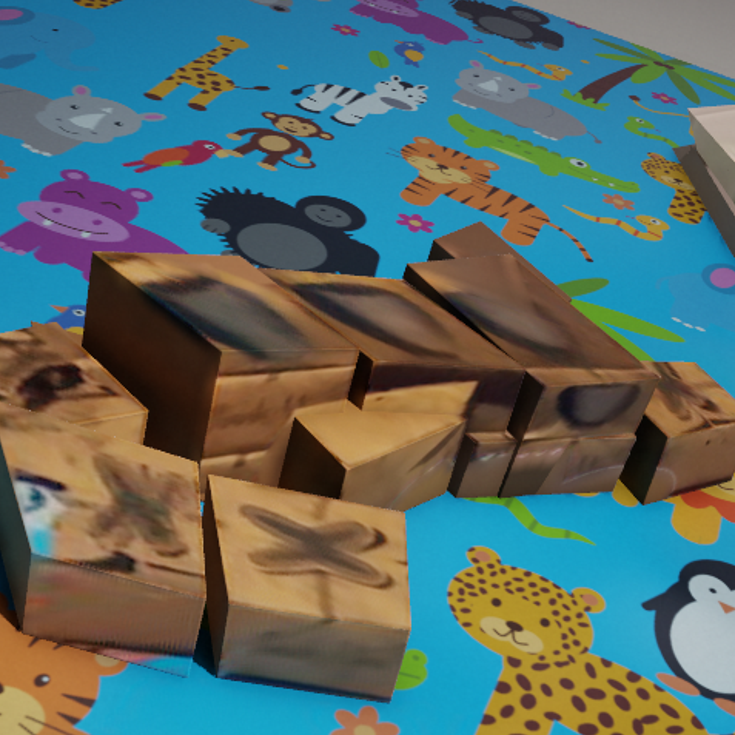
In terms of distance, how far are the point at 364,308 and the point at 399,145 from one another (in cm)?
48.4

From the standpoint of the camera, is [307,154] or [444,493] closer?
[444,493]

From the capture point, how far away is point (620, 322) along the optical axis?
0.99 m

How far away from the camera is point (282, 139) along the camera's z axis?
1135mm

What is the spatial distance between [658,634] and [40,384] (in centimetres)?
36.0

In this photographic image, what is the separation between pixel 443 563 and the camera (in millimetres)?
704

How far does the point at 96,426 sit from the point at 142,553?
11.2 cm

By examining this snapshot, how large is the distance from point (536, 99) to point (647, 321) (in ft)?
1.49

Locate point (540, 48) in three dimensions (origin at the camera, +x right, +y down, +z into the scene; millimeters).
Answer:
(205, -379, 1535)

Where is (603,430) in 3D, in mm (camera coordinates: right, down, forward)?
(141, 38, 765)

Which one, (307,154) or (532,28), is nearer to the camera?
(307,154)

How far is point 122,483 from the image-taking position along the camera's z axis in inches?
24.33

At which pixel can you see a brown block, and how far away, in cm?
[80,555], 57.0 cm

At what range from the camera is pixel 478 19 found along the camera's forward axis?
1.57 m

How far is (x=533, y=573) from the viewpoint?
0.71 m

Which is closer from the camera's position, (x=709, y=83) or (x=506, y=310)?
(x=506, y=310)

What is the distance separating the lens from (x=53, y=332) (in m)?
0.72

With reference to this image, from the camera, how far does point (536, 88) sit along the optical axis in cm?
141.1
